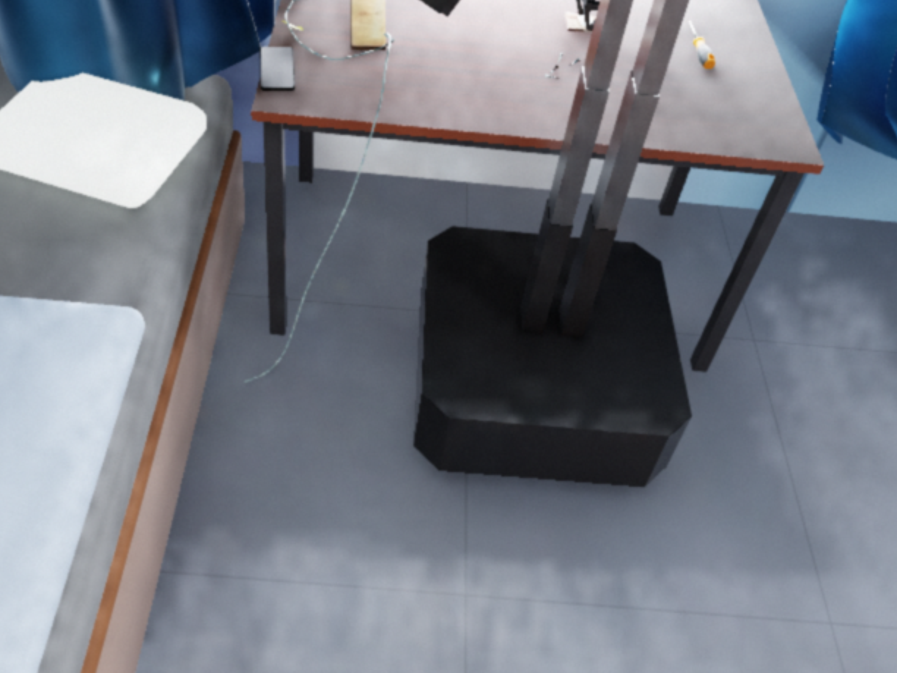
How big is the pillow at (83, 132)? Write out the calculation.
Physical size ~ 40.5 cm
Edges: (2, 108), (180, 161)
Apparent size = sqrt((180 - 2)**2 + (161 - 108)**2) = 186 px
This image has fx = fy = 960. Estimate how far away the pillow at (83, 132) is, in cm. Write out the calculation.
Depth = focal length * physical size / apparent size = 960 * 40.5 / 186 = 209.0 cm
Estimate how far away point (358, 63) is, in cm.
212.2
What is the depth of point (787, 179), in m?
2.071
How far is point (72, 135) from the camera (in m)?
1.995
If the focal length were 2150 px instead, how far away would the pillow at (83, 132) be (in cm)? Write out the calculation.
Depth = focal length * physical size / apparent size = 2150 * 40.5 / 186 = 468.1 cm
